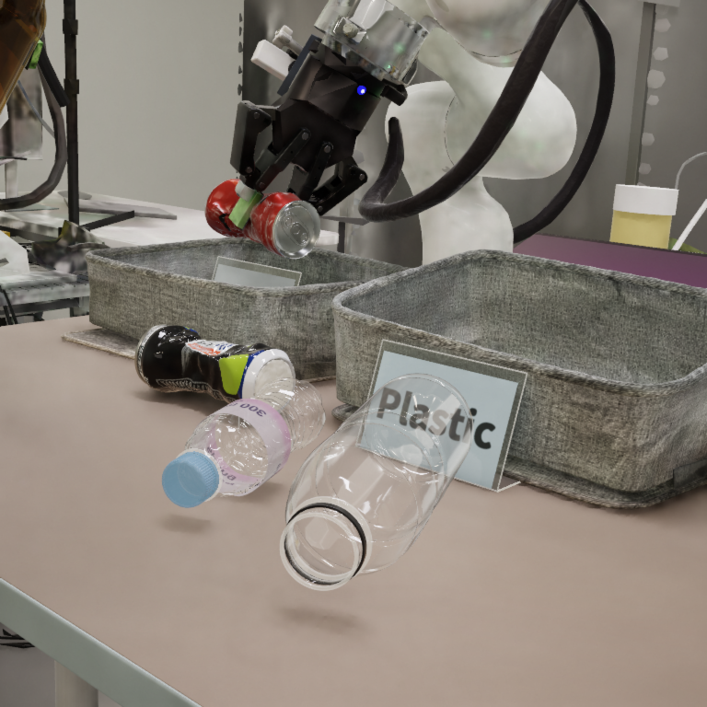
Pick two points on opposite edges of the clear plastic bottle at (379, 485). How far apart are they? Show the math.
True size ≈ 7.0 cm
Edges: (316, 448), (429, 516)
Size in the image = √((429 − 316)² + (516 − 448)²) = 132 px
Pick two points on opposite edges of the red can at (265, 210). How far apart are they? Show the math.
True size ≈ 4.8 cm
Edges: (254, 241), (272, 192)
Size in the image = √((272 − 254)² + (241 − 192)²) = 52 px
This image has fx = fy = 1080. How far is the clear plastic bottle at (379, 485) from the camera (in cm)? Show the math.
Depth = focal length × true size / size in the image = 1080 × 7.0 / 132 = 57.3 cm
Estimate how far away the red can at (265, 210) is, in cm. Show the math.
Depth = focal length × true size / size in the image = 1080 × 4.8 / 52 = 99.7 cm
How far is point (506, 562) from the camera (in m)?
0.596
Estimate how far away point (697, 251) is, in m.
1.995
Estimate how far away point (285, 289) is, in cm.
89.8
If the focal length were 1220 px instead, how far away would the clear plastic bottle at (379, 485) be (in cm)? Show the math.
Depth = focal length × true size / size in the image = 1220 × 7.0 / 132 = 64.7 cm
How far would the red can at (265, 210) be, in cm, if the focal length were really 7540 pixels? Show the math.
Depth = focal length × true size / size in the image = 7540 × 4.8 / 52 = 696.0 cm
